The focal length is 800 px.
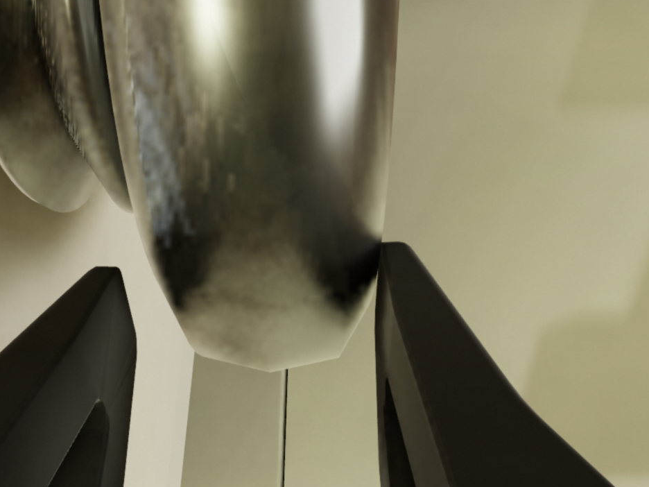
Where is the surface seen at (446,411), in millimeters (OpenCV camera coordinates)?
(9, 12, 57)

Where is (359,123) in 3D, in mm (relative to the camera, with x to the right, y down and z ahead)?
(3, -10, 68)

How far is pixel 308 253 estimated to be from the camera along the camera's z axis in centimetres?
7.5

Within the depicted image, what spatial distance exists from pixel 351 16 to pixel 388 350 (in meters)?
0.032

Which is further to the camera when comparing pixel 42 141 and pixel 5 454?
pixel 42 141

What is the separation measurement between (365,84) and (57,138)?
5.0 centimetres

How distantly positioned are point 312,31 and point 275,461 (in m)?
0.213

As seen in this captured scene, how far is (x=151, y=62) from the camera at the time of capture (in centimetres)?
6.4

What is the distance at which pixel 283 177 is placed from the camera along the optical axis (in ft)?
0.226

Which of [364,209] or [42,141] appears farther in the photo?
[42,141]

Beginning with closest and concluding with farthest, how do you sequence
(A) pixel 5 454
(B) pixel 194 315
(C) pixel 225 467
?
(A) pixel 5 454 → (B) pixel 194 315 → (C) pixel 225 467

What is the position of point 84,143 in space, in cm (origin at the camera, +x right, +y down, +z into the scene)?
(-2.8, -1.2, 9.4)

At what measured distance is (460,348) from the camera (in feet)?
0.214

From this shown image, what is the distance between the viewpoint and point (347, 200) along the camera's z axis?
0.072 m

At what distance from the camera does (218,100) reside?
2.54 inches

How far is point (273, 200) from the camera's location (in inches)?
2.76

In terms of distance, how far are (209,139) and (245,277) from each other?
16 mm

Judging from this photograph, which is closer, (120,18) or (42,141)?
(120,18)

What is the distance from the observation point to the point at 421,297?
74 millimetres

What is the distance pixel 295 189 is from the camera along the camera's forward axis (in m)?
0.070

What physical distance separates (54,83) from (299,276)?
39mm

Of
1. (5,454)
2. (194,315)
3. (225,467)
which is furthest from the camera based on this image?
(225,467)
